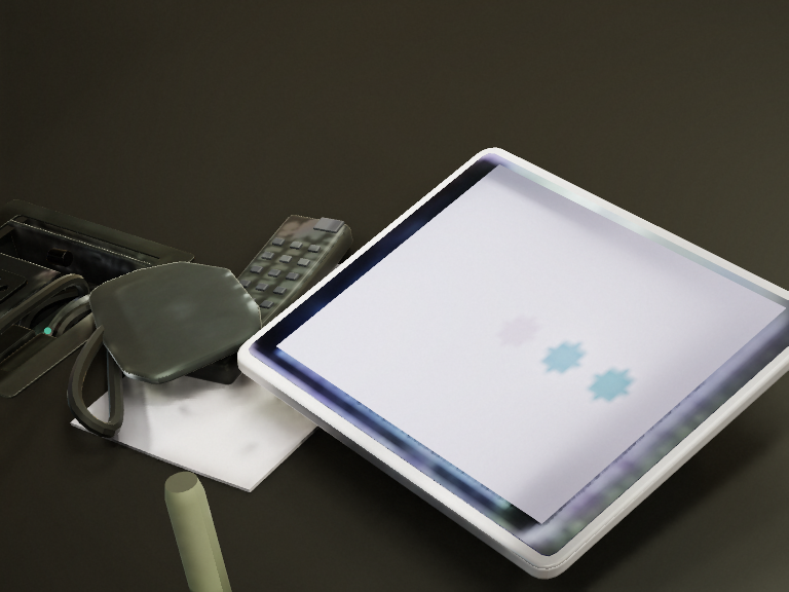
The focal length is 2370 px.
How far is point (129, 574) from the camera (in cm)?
121.0
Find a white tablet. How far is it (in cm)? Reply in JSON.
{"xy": [592, 321], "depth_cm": 120.6}
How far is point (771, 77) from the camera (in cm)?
151.8
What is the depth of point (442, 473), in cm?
116.4
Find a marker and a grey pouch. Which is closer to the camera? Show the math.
Marker: pixel (197, 564), depth ≈ 106.8 cm
Grey pouch: pixel (167, 328), depth ≈ 135.0 cm
Comparison: 106.8 < 135.0
Closer: marker
